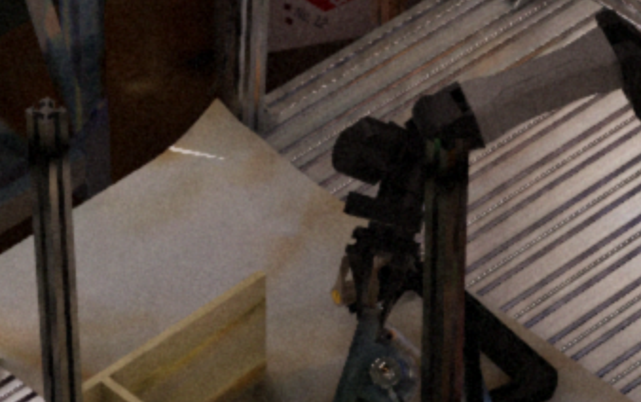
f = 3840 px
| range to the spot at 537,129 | 16.2 feet |
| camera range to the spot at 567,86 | 14.6 feet |
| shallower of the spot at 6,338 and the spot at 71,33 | The spot at 6,338 |
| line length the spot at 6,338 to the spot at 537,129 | 2.5 feet |
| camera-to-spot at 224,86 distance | 19.9 feet |
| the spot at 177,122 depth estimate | 20.0 feet |
